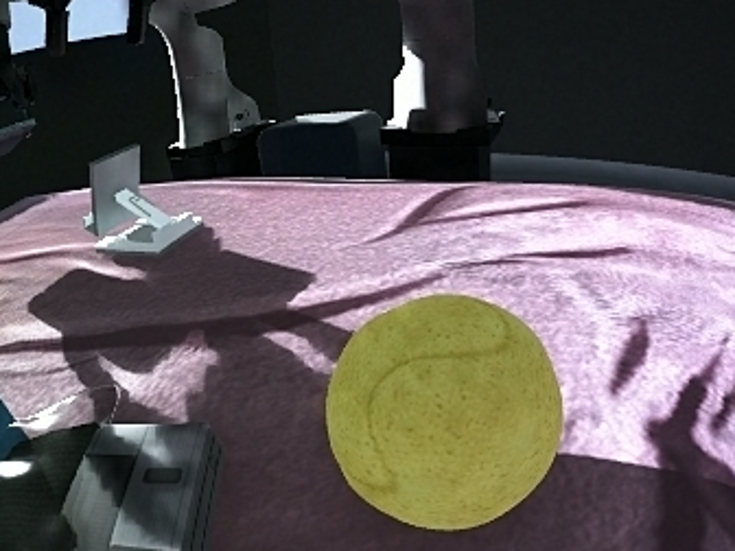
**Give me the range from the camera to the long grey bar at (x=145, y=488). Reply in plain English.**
The camera sees the long grey bar at (x=145, y=488) at a depth of 12.1 cm.

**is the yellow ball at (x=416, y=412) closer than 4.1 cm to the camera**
No.

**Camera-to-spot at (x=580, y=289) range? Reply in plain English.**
The z-distance from the camera to the spot at (x=580, y=289) is 22.6 cm.

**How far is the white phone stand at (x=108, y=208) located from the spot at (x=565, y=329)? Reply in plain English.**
As the crow flies, the white phone stand at (x=108, y=208) to the spot at (x=565, y=329) is 41.1 cm.

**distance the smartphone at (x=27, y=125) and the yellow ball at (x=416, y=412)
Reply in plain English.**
From the smartphone at (x=27, y=125) to the yellow ball at (x=416, y=412) it is 59.3 cm.

